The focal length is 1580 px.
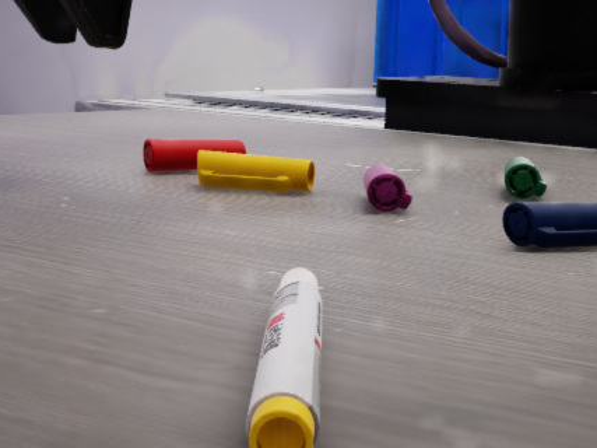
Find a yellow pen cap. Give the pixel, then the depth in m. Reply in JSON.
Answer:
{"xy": [295, 178], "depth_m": 0.537}

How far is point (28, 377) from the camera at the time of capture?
0.883 feet

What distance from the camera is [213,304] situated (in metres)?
0.339

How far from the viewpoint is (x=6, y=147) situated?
665 millimetres

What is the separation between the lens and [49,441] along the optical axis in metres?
0.231

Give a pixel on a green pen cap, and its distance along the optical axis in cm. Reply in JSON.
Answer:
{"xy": [518, 174], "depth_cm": 54.2}

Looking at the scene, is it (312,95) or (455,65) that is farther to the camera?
(455,65)

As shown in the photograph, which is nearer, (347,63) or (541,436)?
(541,436)

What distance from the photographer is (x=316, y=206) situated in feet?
1.666

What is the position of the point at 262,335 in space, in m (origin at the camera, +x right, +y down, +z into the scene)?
(-0.007, 0.022, 0.309)

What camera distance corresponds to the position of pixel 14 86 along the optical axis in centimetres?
93.3

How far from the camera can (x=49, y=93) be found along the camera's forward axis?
3.133ft

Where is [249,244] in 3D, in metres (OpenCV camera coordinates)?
(-0.013, 0.005, 0.424)

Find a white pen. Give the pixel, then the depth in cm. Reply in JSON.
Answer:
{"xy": [298, 325], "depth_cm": 26.8}

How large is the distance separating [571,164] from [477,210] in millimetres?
176

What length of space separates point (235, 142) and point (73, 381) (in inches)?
13.45

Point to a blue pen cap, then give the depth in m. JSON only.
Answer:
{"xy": [554, 216], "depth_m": 0.431}

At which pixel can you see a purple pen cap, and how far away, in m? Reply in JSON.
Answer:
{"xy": [392, 191], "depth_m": 0.496}

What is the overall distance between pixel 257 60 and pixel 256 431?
0.897m

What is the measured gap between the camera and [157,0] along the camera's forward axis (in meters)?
1.017

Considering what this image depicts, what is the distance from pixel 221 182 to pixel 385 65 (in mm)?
727

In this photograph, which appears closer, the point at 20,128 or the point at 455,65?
the point at 20,128
